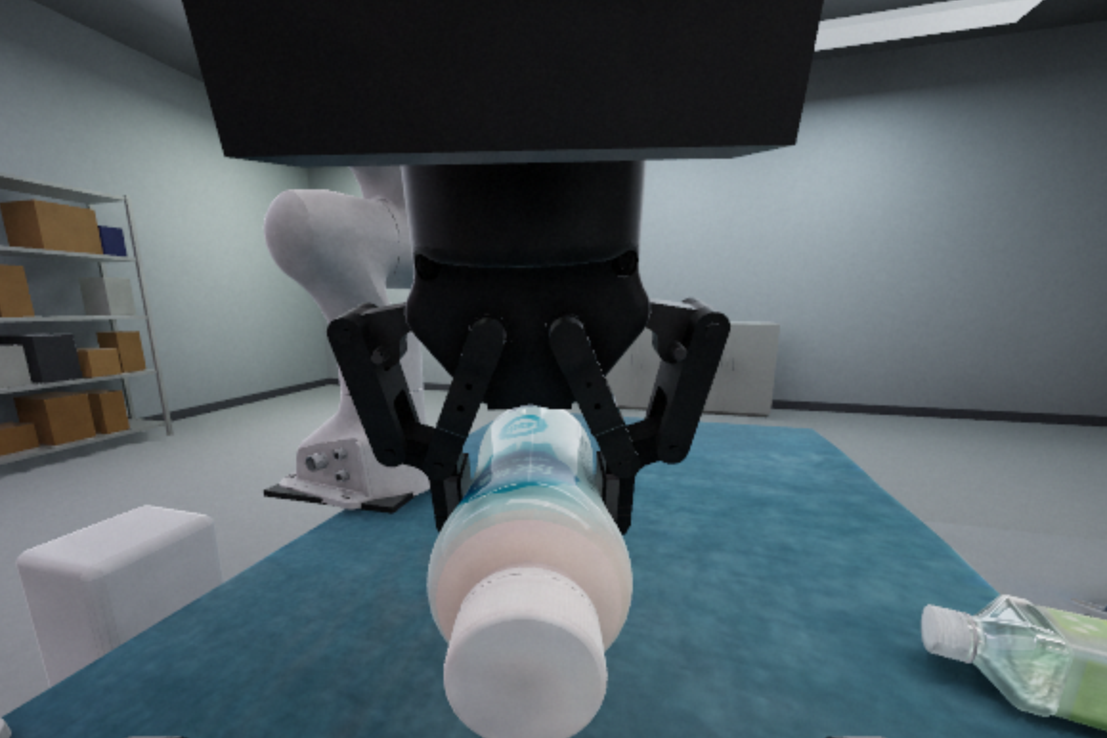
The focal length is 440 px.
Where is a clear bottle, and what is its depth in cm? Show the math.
Position in the image: (1086, 689)
Edges: (1045, 716), (1071, 612)
Size in the image = √((1071 − 1045)² + (716 − 612)²) = 107 px
Actual size ≈ 7.1 cm
Distance from the camera = focal length × actual size / size in the image = 440 × 7.1 / 107 = 29.2 cm
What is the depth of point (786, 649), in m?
0.34
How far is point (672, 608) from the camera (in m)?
0.39
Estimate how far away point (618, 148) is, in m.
0.07
